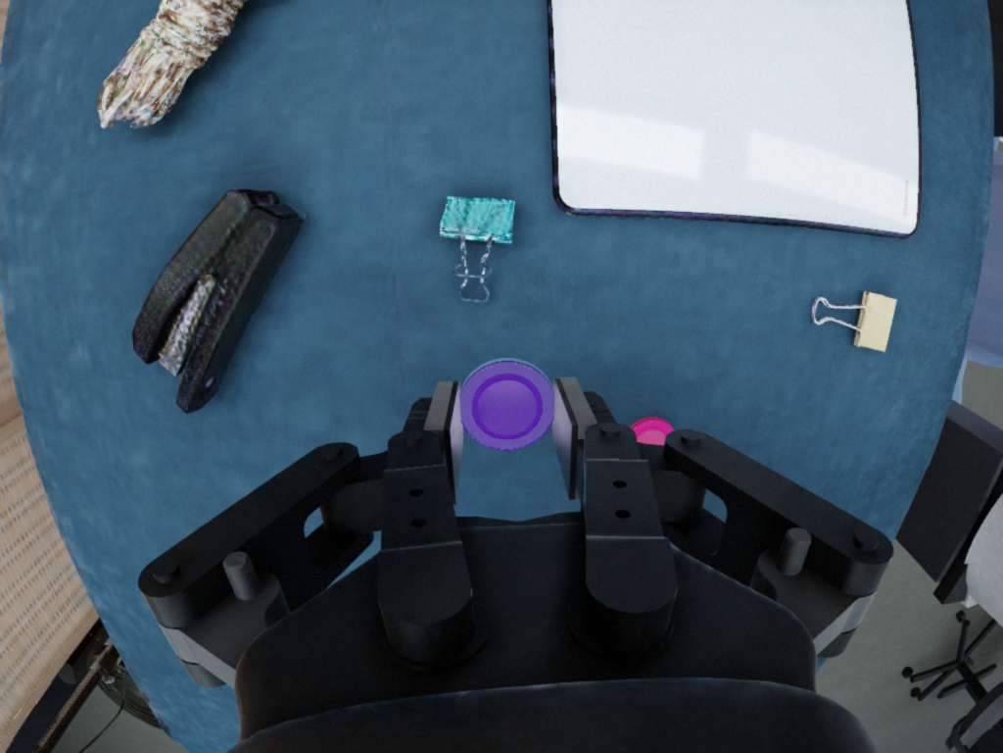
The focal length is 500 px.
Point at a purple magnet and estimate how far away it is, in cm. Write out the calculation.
Position in the image: (501, 399)
Edges: (460, 404), (554, 404)
Span in the image = 554 - 460 = 94 px
True span: about 2.9 cm
Depth = focal length * true span / span in the image = 500 * 2.9 / 94 = 15.4 cm
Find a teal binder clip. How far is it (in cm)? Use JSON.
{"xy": [499, 218], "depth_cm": 21.8}
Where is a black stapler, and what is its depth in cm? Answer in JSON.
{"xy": [184, 318], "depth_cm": 22.5}
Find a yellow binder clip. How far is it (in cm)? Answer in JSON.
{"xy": [883, 314], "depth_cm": 23.2}
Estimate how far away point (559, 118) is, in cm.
21.1
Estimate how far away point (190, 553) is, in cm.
7.3
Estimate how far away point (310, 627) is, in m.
0.062
